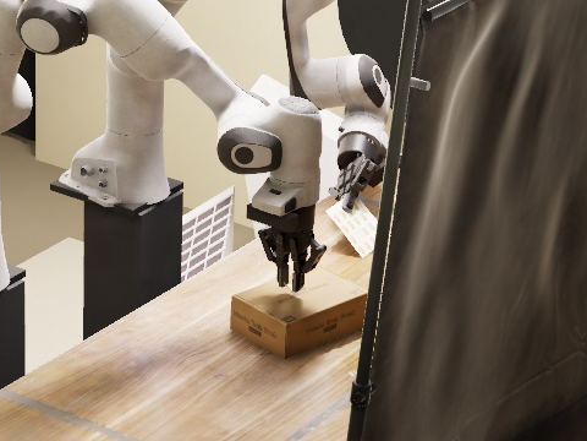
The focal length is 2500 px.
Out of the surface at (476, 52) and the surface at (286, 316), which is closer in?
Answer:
the surface at (476, 52)
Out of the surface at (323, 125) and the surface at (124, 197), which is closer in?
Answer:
the surface at (124, 197)
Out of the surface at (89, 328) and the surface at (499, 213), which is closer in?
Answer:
the surface at (499, 213)
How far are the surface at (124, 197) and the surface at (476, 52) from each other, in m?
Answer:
~1.42 m
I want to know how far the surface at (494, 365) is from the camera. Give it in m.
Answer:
~4.00 m
